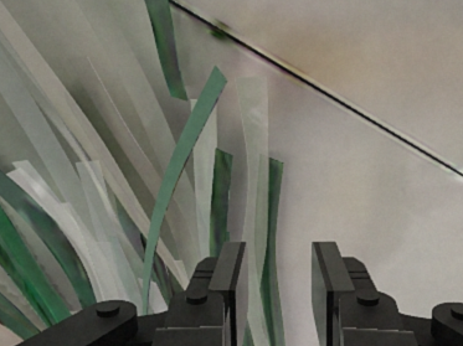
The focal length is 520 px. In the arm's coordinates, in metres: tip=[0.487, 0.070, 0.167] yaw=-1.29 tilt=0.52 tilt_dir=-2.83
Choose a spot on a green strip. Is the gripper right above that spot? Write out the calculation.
Green strip: pixel (189, 134)
Where the gripper would land: (273, 131)
Offset right in the picture ≈ -0.030 m
Offset up in the picture ≈ 0.016 m
Picture right, in the arm's axes = (cos(yaw), sin(yaw)) = (cos(-1.29), sin(-1.29)) = (0.277, -0.961)
Picture up, in the arm's axes = (-sin(yaw), cos(yaw)) = (0.961, 0.277)
Move = offset right · picture right + offset up · picture up = -0.030 · (0.277, -0.961) + 0.016 · (0.961, 0.277) = (0.007, 0.033) m
Goal = tip + move = (0.487, 0.070) + (0.007, 0.033) = (0.494, 0.103) m
Length of the move = √(0.007² + 0.033²) = 0.034 m
Lined up (within 0.02 m)? 0.034 ≥ 0.02, so no
